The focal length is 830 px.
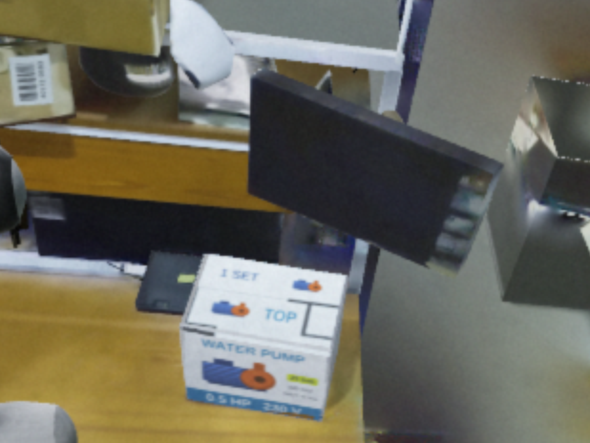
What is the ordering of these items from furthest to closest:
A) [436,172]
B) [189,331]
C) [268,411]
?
[268,411] → [189,331] → [436,172]

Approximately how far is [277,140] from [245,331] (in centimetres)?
35.8

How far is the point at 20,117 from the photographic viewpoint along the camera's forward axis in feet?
5.353

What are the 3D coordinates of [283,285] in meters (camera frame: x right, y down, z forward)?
(-0.020, 0.129, 1.653)

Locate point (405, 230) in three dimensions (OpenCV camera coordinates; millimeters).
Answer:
(200, 17, 1490)

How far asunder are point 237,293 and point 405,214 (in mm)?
378

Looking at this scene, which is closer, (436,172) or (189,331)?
(436,172)

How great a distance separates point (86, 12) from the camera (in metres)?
1.426

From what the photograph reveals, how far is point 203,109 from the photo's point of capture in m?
1.692

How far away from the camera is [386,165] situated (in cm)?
141.6

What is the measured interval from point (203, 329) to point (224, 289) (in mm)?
104

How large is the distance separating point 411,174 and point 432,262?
0.194 meters

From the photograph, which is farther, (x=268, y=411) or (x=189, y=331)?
(x=268, y=411)

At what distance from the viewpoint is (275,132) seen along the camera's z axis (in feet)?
4.918

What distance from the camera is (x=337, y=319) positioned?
62.95 inches

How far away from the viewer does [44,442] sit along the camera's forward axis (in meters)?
1.048

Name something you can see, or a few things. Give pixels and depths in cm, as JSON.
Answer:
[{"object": "black computer monitor", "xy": [421, 222], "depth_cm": 145.9}, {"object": "white printed product box", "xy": [249, 342], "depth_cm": 156.4}]

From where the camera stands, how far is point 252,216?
1889 millimetres
